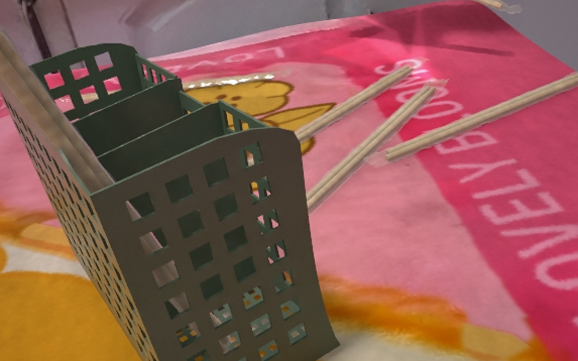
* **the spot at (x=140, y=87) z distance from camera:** 0.405 metres
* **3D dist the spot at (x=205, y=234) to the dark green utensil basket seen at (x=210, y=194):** 0.016 metres
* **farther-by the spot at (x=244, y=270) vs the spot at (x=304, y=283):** 0.065 metres
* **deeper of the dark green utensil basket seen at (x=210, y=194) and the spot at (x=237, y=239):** the spot at (x=237, y=239)
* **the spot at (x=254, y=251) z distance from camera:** 0.266 metres
